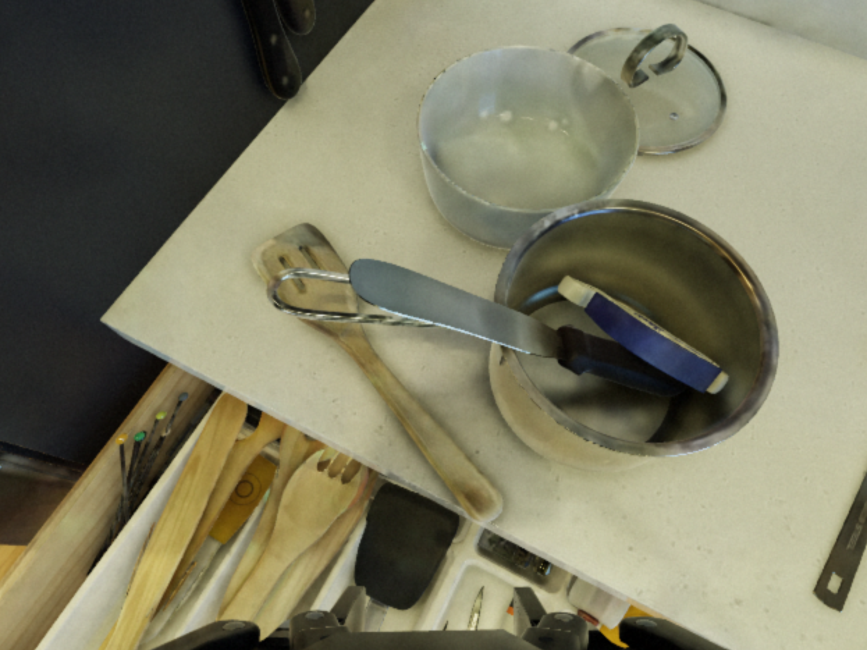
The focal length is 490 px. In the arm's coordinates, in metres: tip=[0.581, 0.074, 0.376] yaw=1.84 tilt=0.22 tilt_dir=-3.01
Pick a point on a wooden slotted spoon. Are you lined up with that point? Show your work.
Wooden slotted spoon: pixel (450, 454)
Where the gripper would land: (432, 581)
Offset right in the picture ≈ 0.011 m
Offset up in the picture ≈ 0.090 m
Picture right, in the arm's axes = (cos(yaw), sin(yaw)) = (cos(1.84), sin(1.84)) = (-0.266, 0.964)
Picture up, in the arm's axes = (-sin(yaw), cos(yaw)) = (-0.964, -0.266)
Move = offset right · picture right + offset up · picture up = 0.011 · (-0.266, 0.964) + 0.090 · (-0.964, -0.266) = (-0.090, -0.013) m
Target = tip + move = (0.581, 0.074) + (-0.090, -0.013) = (0.491, 0.061) m
Distance to move = √((-0.090)² + (-0.013)²) = 0.091 m
Lined up (within 0.02 m)? 0.091 ≥ 0.02, so no
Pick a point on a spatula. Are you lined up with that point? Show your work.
Spatula: pixel (397, 291)
Where the gripper would land: (432, 581)
Offset right in the picture ≈ -0.021 m
Offset up in the picture ≈ 0.143 m
Picture right, in the arm's axes = (cos(yaw), sin(yaw)) = (cos(1.84), sin(1.84)) = (-0.266, 0.964)
Picture up, in the arm's axes = (-sin(yaw), cos(yaw)) = (-0.964, -0.266)
Move = offset right · picture right + offset up · picture up = -0.021 · (-0.266, 0.964) + 0.143 · (-0.964, -0.266) = (-0.132, -0.058) m
Target = tip + move = (0.581, 0.074) + (-0.132, -0.058) = (0.449, 0.016) m
Distance to move = √((-0.132)² + (-0.058)²) = 0.144 m
Lined up (within 0.02 m)? 0.144 ≥ 0.02, so no
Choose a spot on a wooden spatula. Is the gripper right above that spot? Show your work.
Wooden spatula: pixel (150, 571)
Where the gripper would land: (432, 581)
Offset right in the picture ≈ -0.257 m
Offset up in the picture ≈ 0.010 m
Picture right, in the arm's axes = (cos(yaw), sin(yaw)) = (cos(1.84), sin(1.84)) = (-0.266, 0.964)
Picture up, in the arm's axes = (-sin(yaw), cos(yaw)) = (-0.964, -0.266)
Move = offset right · picture right + offset up · picture up = -0.257 · (-0.266, 0.964) + 0.010 · (-0.964, -0.266) = (0.059, -0.250) m
Target = tip + move = (0.581, 0.074) + (0.059, -0.250) = (0.640, -0.176) m
Distance to move = √(0.059² + (-0.250)²) = 0.257 m
Lined up (within 0.02 m)? 0.257 ≥ 0.02, so no
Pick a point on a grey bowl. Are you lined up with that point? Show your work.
Grey bowl: pixel (482, 123)
Where the gripper would land: (432, 581)
Offset right in the picture ≈ 0.044 m
Offset up in the picture ≈ 0.412 m
Picture right, in the arm's axes = (cos(yaw), sin(yaw)) = (cos(1.84), sin(1.84)) = (-0.266, 0.964)
Picture up, in the arm's axes = (-sin(yaw), cos(yaw)) = (-0.964, -0.266)
Move = offset right · picture right + offset up · picture up = 0.044 · (-0.266, 0.964) + 0.412 · (-0.964, -0.266) = (-0.409, -0.067) m
Target = tip + move = (0.581, 0.074) + (-0.409, -0.067) = (0.172, 0.007) m
Distance to move = √((-0.409)² + (-0.067)²) = 0.414 m
Lined up (within 0.02 m)? 0.414 ≥ 0.02, so no
